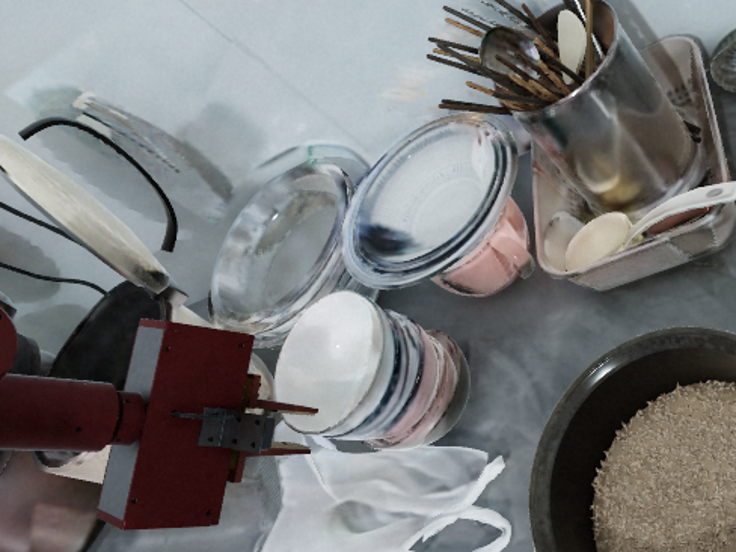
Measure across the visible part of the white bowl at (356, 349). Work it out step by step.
Actual size ≈ 12.9 cm
Opposite edges: (301, 433), (369, 297)
Apparent size = √((369 − 301)² + (433 − 297)²) = 152 px
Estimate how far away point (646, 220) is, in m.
0.69
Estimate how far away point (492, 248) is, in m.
0.78
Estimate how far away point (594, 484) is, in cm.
60.1
